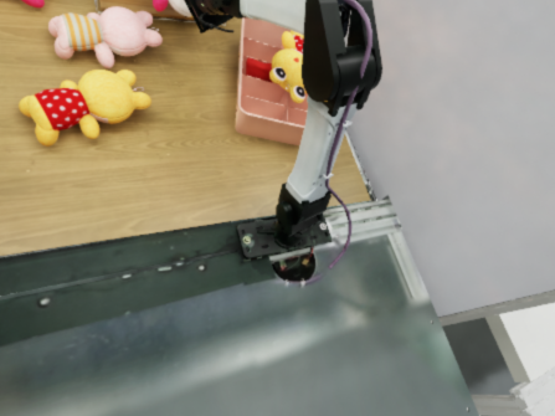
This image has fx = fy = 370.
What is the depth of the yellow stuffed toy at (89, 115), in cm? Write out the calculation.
Physical size ≈ 9.8 cm
Edge pixels: (77, 85), (98, 135)
Size in pixels = √((98 − 77)² + (135 − 85)²) = 54 px
Depth = focal length × physical size ÷ size in pixels = 370 × 9.8 ÷ 54 = 67.1 cm
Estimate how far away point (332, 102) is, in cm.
48.8
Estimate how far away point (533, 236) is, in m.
0.641
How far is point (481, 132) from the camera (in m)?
0.699
